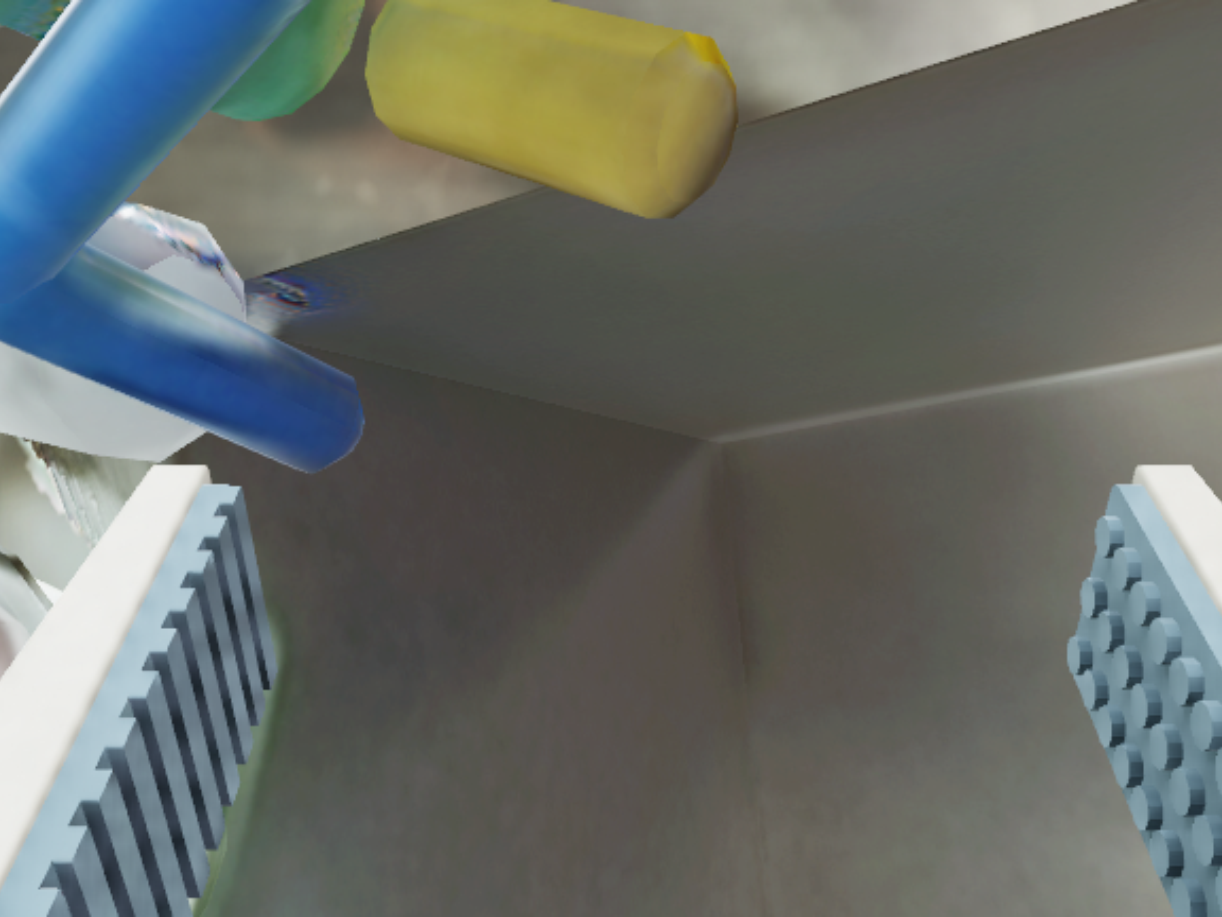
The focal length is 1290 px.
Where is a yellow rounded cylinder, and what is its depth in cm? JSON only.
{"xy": [592, 96], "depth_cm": 26.2}
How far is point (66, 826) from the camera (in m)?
0.07
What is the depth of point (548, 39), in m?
0.27
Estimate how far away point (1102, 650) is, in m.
0.10
